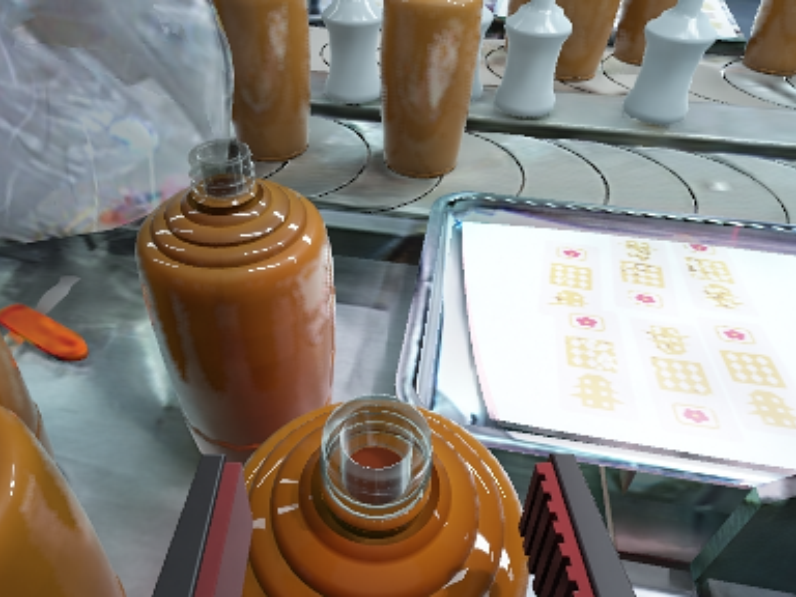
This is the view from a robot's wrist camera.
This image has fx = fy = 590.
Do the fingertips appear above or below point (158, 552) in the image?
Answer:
above
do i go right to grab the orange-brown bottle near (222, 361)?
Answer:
no
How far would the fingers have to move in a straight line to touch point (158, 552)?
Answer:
about 23.8 cm
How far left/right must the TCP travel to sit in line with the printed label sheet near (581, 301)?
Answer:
right: 13.9 cm
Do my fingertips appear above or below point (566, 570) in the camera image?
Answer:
above
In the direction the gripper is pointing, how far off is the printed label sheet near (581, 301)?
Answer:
about 23.7 cm
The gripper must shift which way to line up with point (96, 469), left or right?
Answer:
left
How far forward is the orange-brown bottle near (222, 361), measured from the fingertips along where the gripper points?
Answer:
about 11.2 cm
